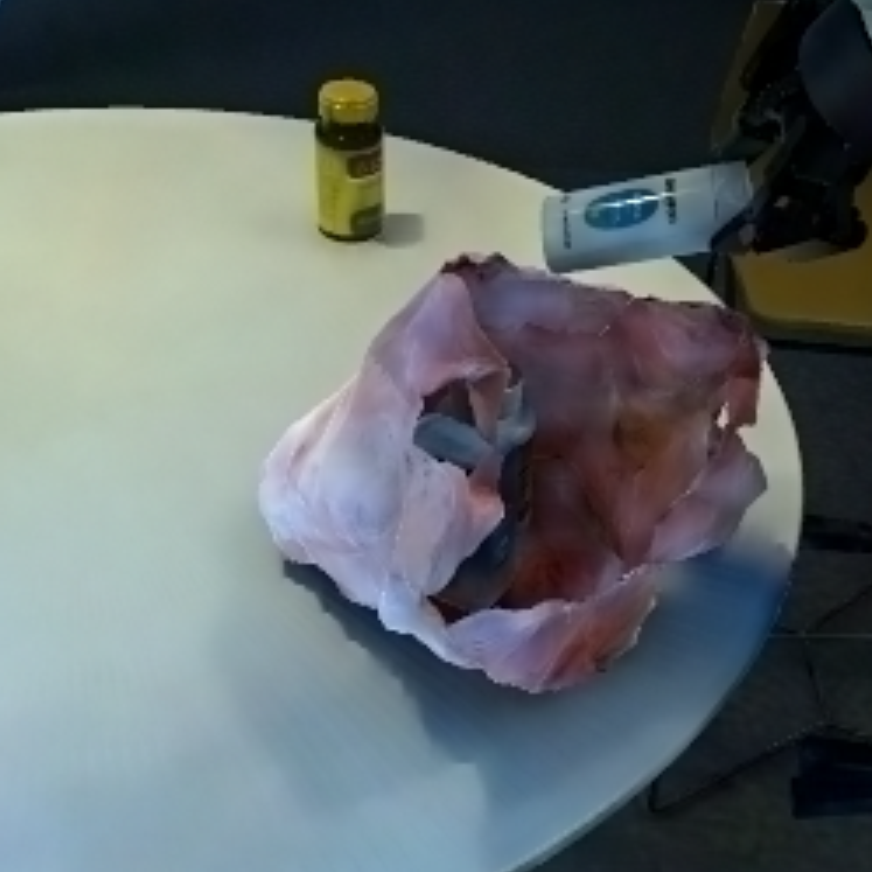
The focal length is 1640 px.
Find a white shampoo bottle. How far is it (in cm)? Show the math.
Pixel: (656, 215)
Endpoints: (543, 235), (717, 207)
Size in the image = √((717 − 543)² + (235 − 207)²) = 176 px
Real size ≈ 9.5 cm
Depth = focal length × real size / size in the image = 1640 × 9.5 / 176 = 88.5 cm
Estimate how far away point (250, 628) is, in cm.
85.6
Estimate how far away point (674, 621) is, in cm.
87.9
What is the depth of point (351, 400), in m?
0.798
